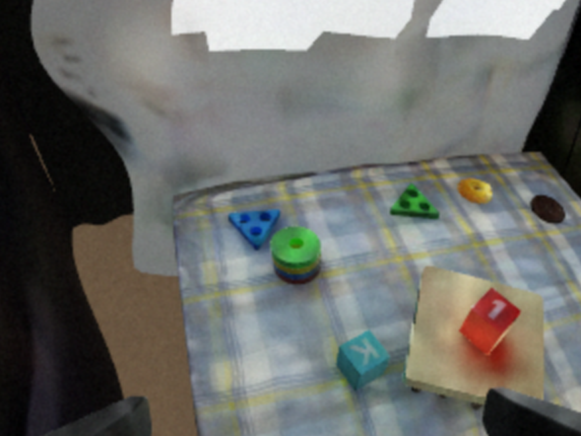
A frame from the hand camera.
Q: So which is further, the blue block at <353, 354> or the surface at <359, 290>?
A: surface at <359, 290>
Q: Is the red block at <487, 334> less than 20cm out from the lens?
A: no
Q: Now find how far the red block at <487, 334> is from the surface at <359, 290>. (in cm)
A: 13.7
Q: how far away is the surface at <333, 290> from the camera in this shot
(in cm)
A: 40.5
